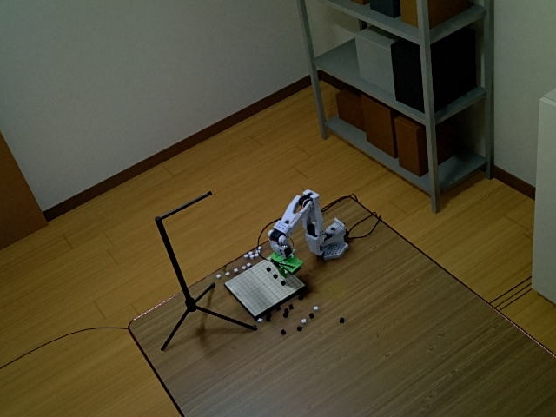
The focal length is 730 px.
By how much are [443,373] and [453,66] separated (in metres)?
1.67

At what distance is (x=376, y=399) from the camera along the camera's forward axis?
188.2cm

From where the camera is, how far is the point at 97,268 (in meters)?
3.65

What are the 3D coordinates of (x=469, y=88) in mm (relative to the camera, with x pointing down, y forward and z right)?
(-541, 3299, 861)

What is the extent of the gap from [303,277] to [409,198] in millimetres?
1478

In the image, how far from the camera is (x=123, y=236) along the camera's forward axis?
12.458 ft

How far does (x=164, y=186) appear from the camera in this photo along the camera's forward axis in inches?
160.30

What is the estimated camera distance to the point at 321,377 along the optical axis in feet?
6.45

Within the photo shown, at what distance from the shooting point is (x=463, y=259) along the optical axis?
322.6 centimetres

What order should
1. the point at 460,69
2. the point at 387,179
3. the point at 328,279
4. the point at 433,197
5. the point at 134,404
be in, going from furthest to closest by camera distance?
the point at 387,179
the point at 433,197
the point at 460,69
the point at 134,404
the point at 328,279

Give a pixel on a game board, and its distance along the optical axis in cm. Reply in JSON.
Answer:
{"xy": [263, 294], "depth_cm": 221.7}

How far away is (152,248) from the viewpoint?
3679 mm

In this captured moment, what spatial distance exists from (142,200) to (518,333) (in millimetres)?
2505

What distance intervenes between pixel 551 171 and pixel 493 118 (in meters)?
0.90

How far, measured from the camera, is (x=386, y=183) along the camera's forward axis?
12.217 feet

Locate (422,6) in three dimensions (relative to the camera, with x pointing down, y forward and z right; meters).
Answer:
(-0.775, 2.812, 0.555)

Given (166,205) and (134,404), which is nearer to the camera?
(134,404)

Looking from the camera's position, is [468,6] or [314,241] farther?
[468,6]
